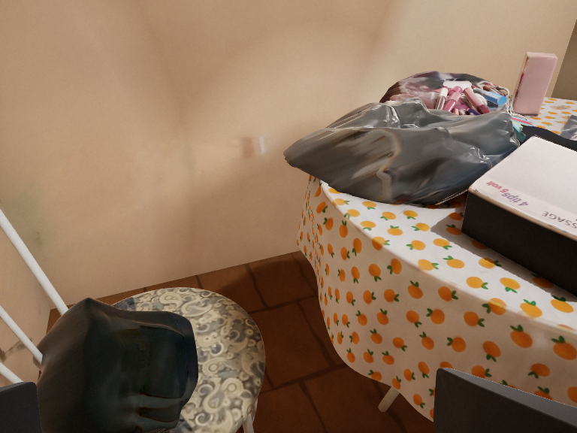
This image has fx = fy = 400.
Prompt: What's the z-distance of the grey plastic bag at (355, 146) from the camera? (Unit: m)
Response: 0.55m

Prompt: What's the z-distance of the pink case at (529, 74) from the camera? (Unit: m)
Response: 0.81m

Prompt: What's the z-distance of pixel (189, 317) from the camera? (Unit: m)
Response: 0.81m

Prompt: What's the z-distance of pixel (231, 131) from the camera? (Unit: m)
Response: 1.38m

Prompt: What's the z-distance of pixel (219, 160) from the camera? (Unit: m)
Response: 1.42m

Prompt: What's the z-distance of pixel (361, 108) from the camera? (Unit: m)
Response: 0.69m

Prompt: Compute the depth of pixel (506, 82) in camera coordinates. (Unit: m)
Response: 1.70m

